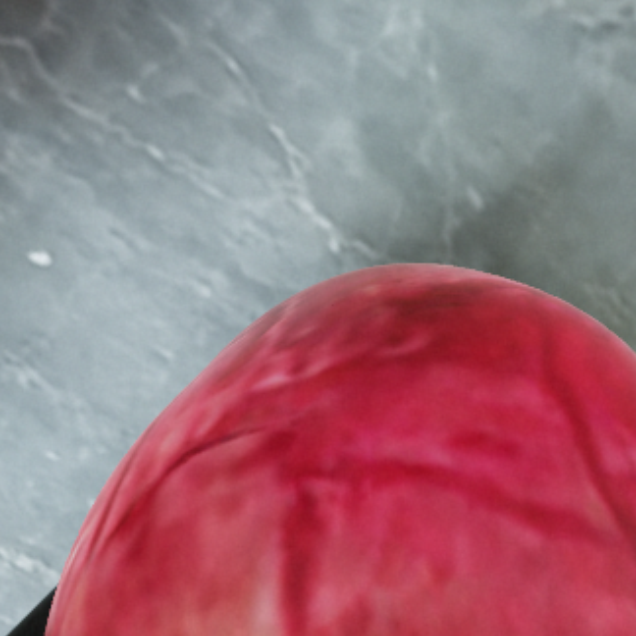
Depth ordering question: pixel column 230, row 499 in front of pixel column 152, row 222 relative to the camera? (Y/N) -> Y.
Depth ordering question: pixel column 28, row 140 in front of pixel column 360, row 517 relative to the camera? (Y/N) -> N.
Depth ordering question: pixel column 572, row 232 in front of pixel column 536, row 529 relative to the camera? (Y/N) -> N.
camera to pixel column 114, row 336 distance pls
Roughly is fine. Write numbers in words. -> Sixteen centimetres.
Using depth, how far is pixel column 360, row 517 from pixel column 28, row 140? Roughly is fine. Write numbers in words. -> Ten centimetres.
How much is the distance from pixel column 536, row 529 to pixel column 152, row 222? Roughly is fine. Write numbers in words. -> Nine centimetres.
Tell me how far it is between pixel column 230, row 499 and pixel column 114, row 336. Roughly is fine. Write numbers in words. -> Nine centimetres.
